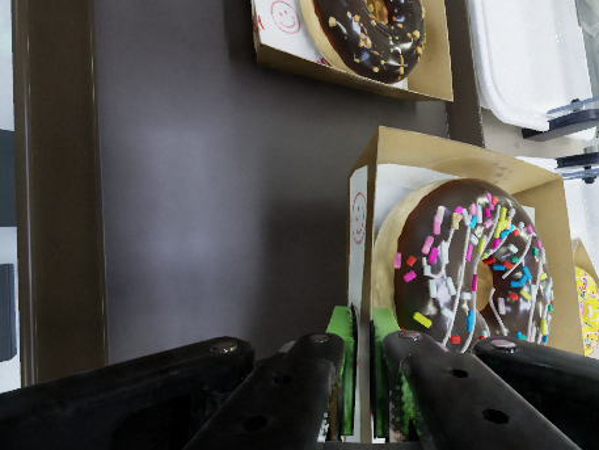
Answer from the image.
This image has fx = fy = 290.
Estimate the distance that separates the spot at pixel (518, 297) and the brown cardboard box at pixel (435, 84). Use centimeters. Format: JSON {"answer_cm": 16.0}
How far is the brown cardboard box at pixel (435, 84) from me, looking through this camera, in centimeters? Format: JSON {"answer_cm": 19.5}
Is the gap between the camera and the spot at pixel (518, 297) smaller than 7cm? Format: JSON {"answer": false}
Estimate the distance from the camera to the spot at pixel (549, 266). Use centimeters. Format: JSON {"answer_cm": 13.9}
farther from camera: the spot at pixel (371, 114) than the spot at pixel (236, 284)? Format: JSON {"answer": true}
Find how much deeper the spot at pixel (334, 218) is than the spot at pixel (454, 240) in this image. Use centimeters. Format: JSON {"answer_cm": 8.5}
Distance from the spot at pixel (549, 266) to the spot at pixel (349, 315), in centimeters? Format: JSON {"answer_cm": 12.9}
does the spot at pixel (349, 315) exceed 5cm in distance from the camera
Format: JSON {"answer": true}
